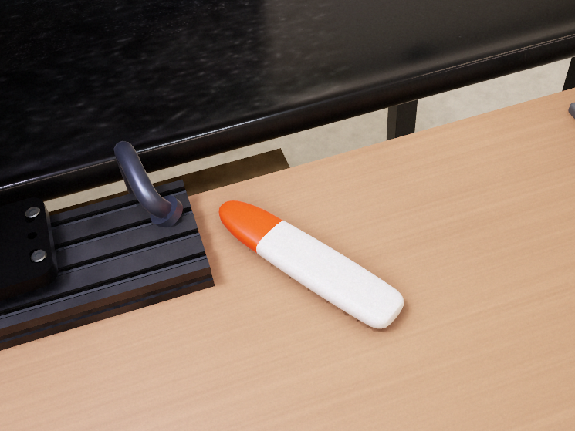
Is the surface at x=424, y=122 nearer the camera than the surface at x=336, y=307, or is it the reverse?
the surface at x=336, y=307
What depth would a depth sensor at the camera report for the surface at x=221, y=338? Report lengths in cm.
around 41.8 cm
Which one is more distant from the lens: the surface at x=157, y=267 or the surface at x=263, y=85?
the surface at x=263, y=85
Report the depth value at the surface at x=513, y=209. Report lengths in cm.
around 46.9 cm
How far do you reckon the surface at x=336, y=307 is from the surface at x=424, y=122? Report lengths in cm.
around 124.1 cm
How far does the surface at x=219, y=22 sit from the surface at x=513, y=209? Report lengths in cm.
around 29.8 cm
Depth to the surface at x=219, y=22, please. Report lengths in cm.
around 60.2 cm
